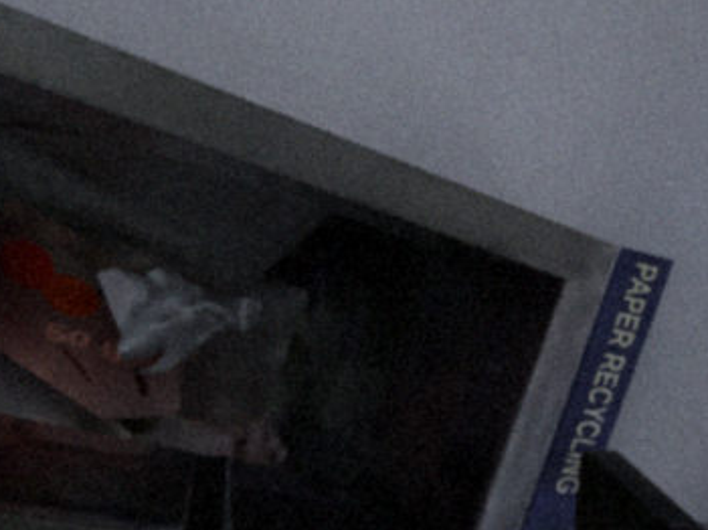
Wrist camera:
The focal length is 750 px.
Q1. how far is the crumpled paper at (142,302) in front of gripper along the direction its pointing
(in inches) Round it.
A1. Approximately 8 inches

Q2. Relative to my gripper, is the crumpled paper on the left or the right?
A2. Left

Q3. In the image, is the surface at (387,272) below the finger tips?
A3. No

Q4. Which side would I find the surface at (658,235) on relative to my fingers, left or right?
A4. Right

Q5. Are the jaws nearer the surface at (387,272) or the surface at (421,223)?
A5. The surface at (421,223)

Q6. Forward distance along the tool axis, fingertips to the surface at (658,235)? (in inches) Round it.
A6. Approximately 6 inches

